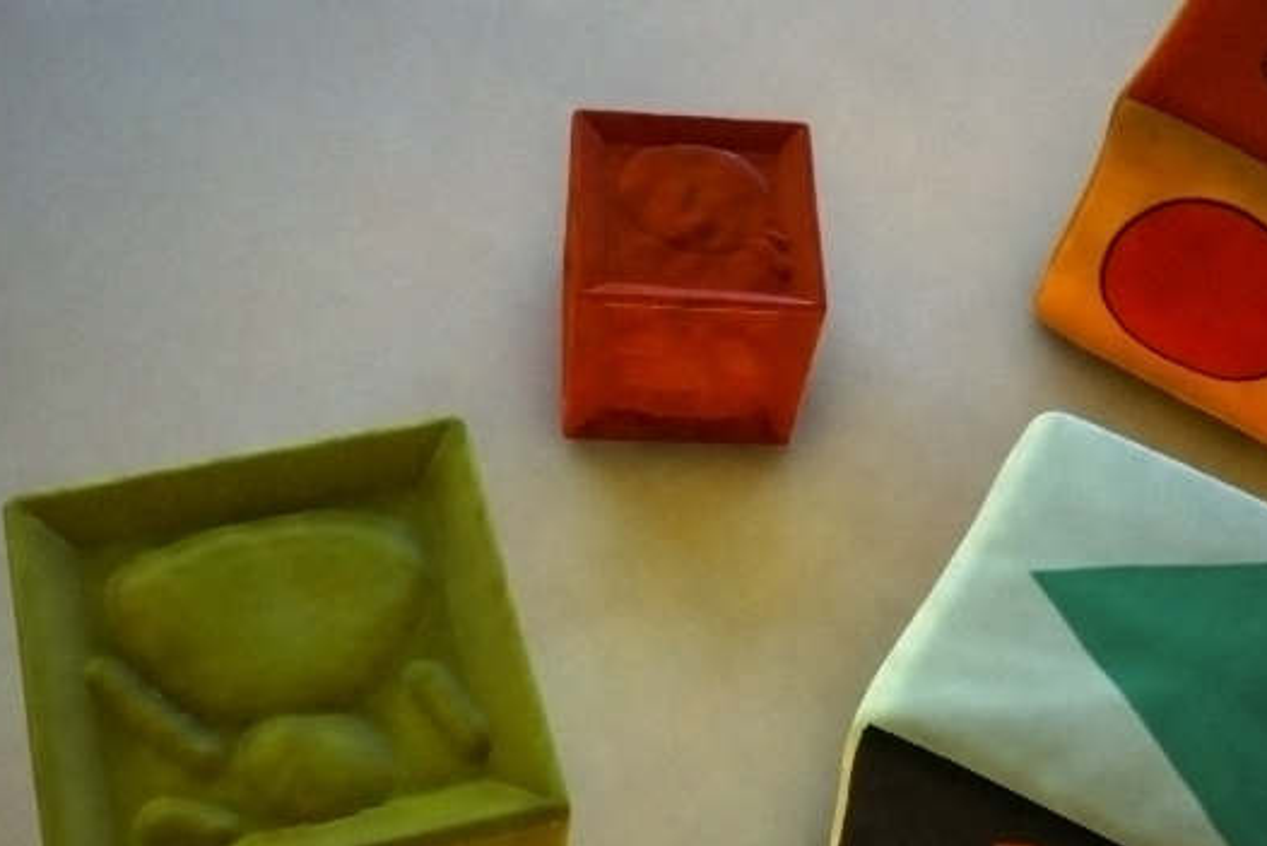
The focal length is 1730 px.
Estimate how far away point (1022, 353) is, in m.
0.431
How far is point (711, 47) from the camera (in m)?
0.471
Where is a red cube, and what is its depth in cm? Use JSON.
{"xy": [716, 292], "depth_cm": 36.5}
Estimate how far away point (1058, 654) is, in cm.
29.5
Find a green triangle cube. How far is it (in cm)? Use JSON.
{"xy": [1056, 842], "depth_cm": 28.8}
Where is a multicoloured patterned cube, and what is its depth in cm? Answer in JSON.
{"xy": [1246, 242], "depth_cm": 37.6}
